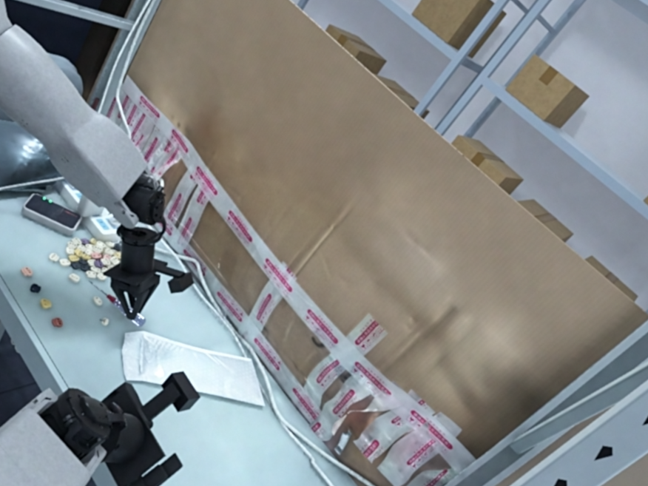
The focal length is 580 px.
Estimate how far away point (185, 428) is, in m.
0.97
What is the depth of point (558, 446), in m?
0.89
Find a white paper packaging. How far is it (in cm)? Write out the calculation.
Position in the image: (160, 362)
Endpoints: (122, 353), (257, 378)
Span in pixels = sqrt((257 - 122)^2 + (378 - 353)^2) = 137 px
Actual span ≈ 26.8 cm
Depth = focal length * actual span / span in pixels = 580 * 26.8 / 137 = 113.5 cm
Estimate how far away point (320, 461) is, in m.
1.10
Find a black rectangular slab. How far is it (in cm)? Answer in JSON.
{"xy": [46, 209], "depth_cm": 115.6}
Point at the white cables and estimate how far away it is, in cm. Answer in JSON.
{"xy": [370, 484], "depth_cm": 107.9}
